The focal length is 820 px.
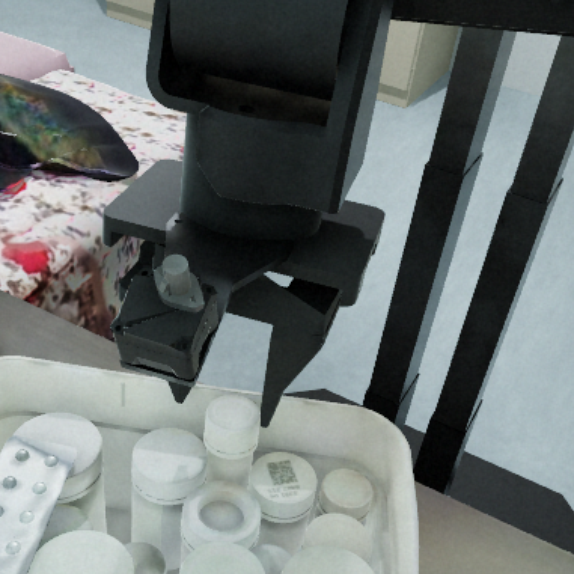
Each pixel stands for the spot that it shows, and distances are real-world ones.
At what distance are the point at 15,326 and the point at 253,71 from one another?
1.127 ft

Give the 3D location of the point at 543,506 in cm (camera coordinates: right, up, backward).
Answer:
(45.5, -39.1, -145.8)

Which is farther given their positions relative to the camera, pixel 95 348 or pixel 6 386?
pixel 95 348

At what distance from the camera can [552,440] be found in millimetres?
1939

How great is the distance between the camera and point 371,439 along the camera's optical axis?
1.316 feet

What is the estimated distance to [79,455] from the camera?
373 mm

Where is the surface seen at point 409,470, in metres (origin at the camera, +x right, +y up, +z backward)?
(0.055, -0.083, -0.367)

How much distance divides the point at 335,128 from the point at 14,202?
4.666ft

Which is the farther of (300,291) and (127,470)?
(127,470)

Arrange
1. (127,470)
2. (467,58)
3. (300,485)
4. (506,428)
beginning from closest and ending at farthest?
(300,485) < (127,470) < (467,58) < (506,428)

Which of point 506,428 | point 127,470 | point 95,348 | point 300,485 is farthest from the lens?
point 506,428

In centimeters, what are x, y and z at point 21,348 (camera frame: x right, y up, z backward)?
(-17.7, -4.1, -54.2)

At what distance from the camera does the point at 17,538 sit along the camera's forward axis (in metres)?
0.33

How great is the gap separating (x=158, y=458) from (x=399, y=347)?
713 millimetres

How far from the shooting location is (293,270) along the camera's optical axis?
301 millimetres

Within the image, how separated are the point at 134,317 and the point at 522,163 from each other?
71.3 cm

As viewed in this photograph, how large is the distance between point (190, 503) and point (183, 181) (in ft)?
0.50

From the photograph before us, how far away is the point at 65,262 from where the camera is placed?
1.51 metres

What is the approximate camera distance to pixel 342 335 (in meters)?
2.17

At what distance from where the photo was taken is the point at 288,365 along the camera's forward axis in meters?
0.33

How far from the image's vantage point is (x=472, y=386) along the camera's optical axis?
3.421 feet

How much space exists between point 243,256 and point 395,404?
85.5cm

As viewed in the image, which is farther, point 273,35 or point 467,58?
point 467,58
